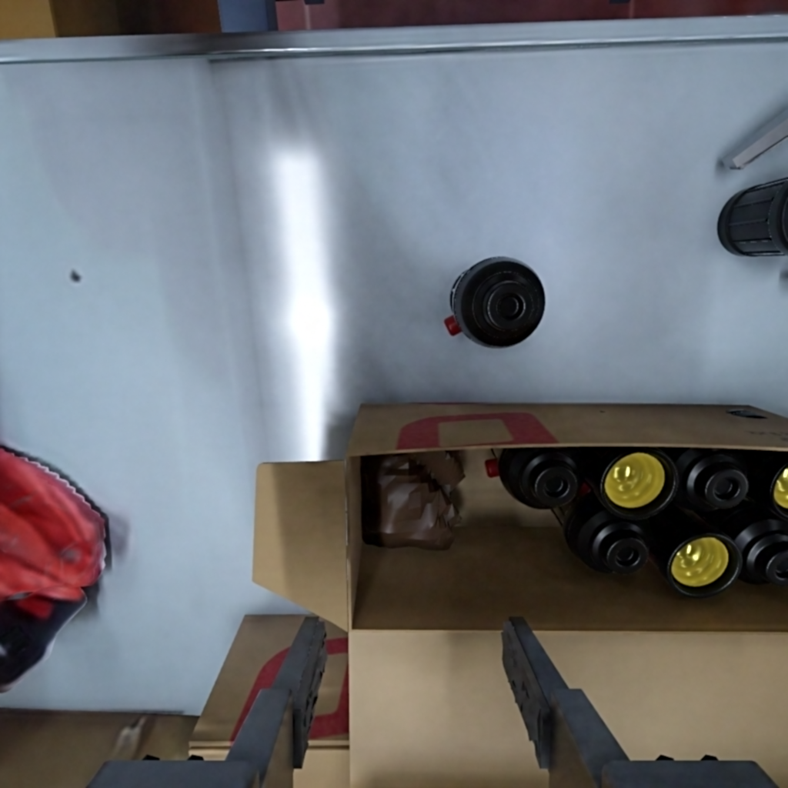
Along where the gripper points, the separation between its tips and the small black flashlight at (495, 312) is 4.7cm.
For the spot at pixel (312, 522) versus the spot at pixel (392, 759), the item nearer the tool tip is the spot at pixel (312, 522).
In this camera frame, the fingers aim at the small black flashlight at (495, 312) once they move up.
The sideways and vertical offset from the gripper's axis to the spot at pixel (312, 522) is 3.9cm to the left and 2.4cm up.
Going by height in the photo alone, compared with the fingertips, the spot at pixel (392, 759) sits lower.
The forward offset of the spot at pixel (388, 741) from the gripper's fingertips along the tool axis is 5.6cm.
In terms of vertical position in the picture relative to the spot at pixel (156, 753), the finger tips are further up.
